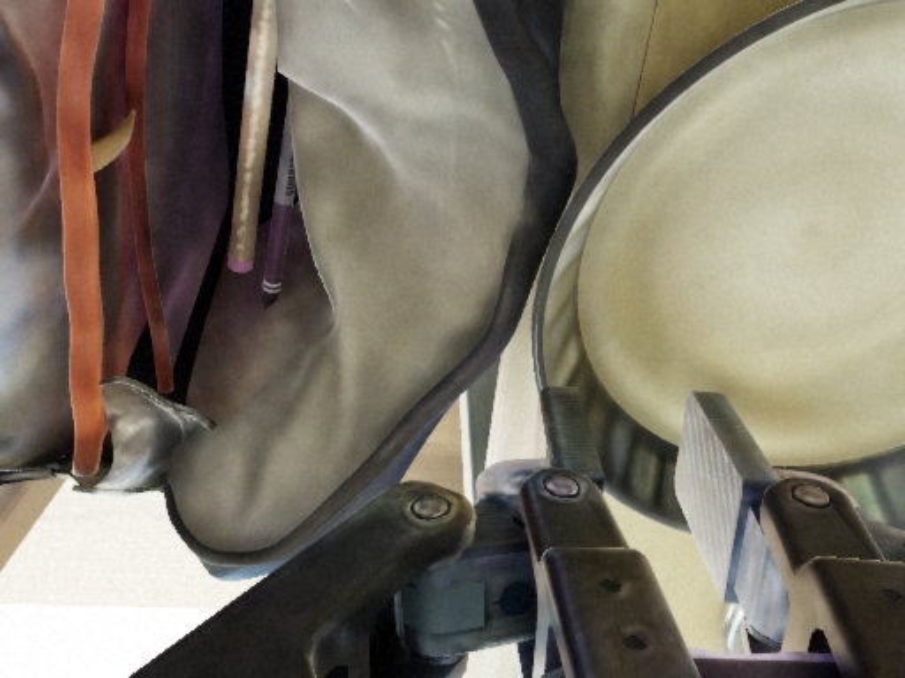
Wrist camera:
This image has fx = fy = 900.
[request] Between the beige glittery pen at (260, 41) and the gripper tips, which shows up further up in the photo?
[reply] The beige glittery pen at (260, 41).
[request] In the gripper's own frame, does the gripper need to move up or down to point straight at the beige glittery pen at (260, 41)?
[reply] up
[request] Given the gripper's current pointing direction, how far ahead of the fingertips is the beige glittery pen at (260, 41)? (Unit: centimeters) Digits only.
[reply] 16.9
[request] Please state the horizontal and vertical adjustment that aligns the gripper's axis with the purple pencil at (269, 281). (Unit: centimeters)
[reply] 11.6 left, then 2.9 down
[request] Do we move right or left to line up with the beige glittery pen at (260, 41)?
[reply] left
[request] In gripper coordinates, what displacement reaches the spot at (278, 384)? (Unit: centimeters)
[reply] 10.2 left, then 5.1 down, then 14.4 forward
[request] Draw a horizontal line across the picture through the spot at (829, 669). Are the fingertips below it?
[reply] No.
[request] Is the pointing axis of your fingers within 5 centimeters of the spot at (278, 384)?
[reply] No.
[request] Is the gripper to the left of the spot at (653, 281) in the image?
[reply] Yes.
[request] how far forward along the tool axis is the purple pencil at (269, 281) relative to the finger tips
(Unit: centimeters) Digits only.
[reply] 20.2
